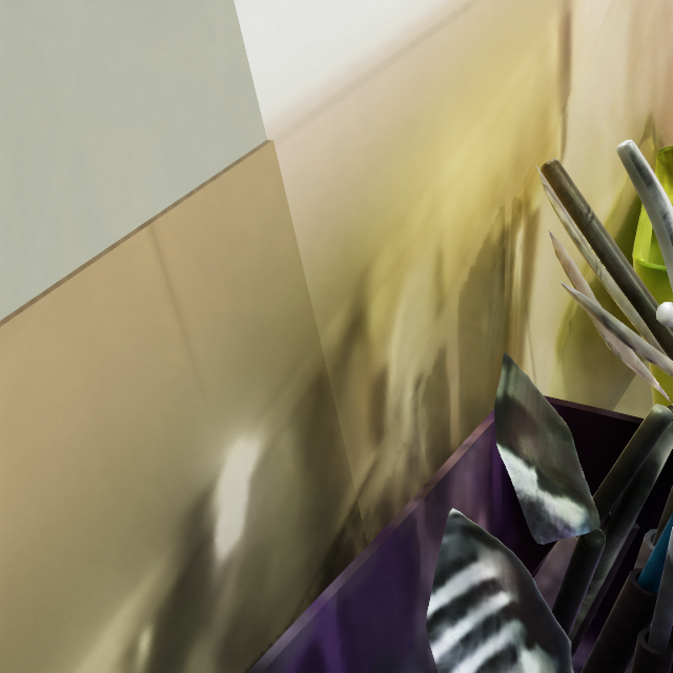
The dark utensil seen at column 624, row 463 lies at roughly 33 centimeters from the camera.
Along the camera's viewing axis, the silvery utensil seen at column 664, row 206 is 31 centimeters out.
As the crow flies, the striped utensil seen at column 500, row 609 to the dark utensil seen at column 624, row 463 is 12 centimeters.
